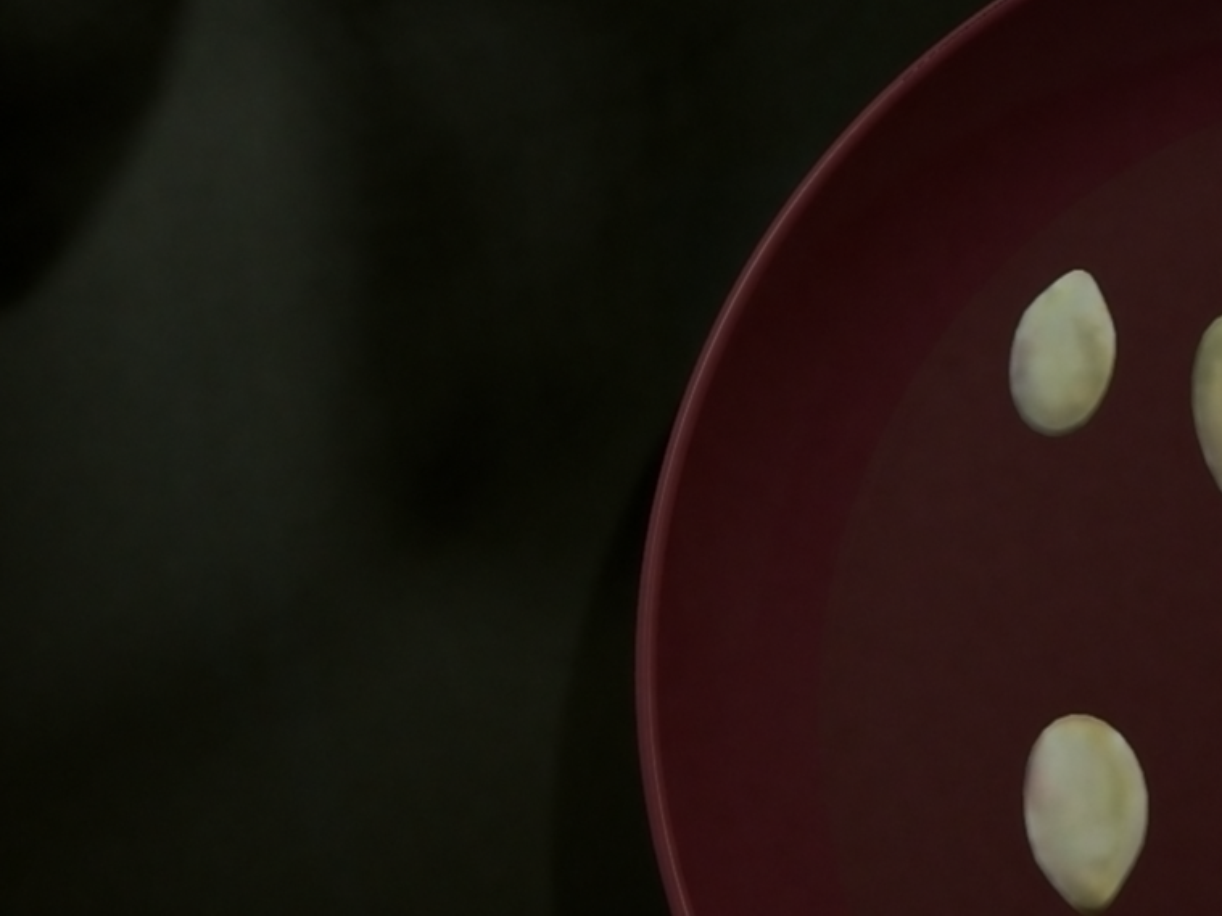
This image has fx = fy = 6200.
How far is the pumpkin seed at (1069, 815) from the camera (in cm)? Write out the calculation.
True size ≈ 1.3 cm
Edge pixels: (1023, 815), (1147, 815)
Apparent size = 1147 - 1023 = 124 px
Distance = focal length * true size / apparent size = 6200 * 1.3 / 124 = 65.0 cm
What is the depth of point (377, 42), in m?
0.699
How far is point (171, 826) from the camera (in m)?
0.667
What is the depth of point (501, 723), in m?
0.670
